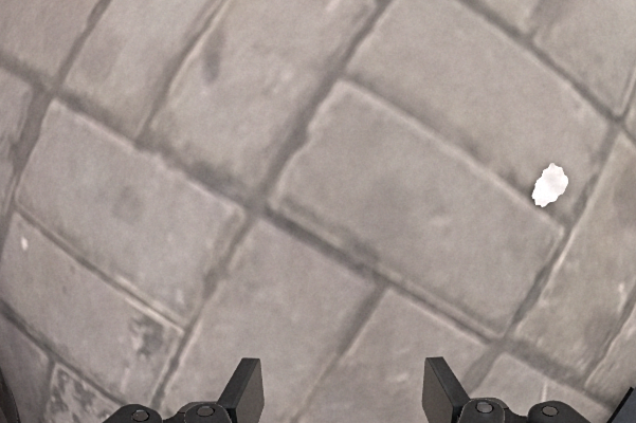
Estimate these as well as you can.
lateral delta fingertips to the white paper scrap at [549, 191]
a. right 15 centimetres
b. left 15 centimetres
a.

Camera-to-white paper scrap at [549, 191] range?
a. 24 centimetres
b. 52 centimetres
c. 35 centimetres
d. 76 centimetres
a.

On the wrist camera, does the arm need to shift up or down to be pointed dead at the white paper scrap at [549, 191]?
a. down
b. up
b.

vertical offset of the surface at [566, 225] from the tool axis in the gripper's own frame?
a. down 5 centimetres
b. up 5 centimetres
b.

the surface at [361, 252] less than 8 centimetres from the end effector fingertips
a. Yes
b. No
b.

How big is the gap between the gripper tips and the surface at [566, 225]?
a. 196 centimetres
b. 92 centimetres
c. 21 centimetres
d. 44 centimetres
c.

